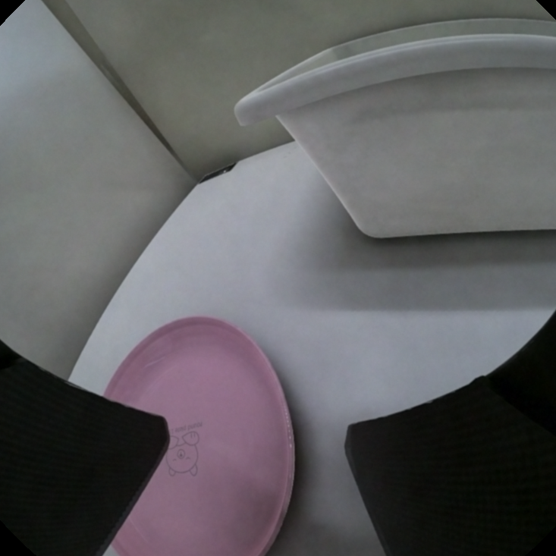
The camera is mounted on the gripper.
Comparing the white plastic bin at (498, 99) with the spot at pixel (189, 403), the nearer to the camera is the white plastic bin at (498, 99).
The distance from the white plastic bin at (498, 99) to the spot at pixel (347, 141) is 0.081 meters.
The spot at pixel (294, 475) sits 0.109 meters from the camera.
The distance between the lens and the spot at pixel (325, 204) is 0.247 meters.
The nearer to the camera, of the spot at pixel (332, 398) and the spot at pixel (138, 400), is the spot at pixel (332, 398).
